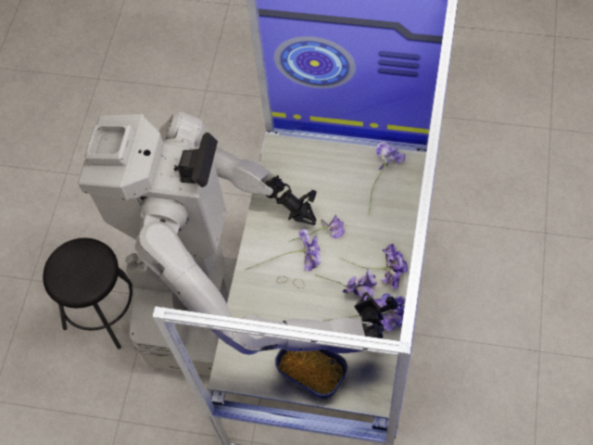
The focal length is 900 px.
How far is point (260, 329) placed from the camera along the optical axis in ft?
7.791

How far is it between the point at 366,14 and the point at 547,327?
5.872 feet

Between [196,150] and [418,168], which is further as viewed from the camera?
[418,168]

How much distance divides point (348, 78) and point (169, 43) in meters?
1.826

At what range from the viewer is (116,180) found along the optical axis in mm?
2779

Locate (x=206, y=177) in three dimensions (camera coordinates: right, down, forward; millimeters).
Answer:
(-279, -139, 2776)

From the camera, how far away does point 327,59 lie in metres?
3.348

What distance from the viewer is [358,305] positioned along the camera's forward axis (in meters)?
3.128

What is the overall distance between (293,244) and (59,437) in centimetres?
141.4

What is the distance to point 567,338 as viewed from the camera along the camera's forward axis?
4049mm

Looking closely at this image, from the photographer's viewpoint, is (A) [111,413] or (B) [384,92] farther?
(A) [111,413]

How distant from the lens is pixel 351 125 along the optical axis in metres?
3.711

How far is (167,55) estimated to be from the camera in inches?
193.54

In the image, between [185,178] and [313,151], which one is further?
[313,151]

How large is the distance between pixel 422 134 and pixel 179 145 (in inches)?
45.28

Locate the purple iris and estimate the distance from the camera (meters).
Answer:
[337,225], 3.484 meters

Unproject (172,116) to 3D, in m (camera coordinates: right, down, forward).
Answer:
(-0.423, -0.362, 3.072)

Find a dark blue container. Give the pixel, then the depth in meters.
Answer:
[321,396], 3.180 meters

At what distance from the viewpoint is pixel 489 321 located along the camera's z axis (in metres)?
4.107
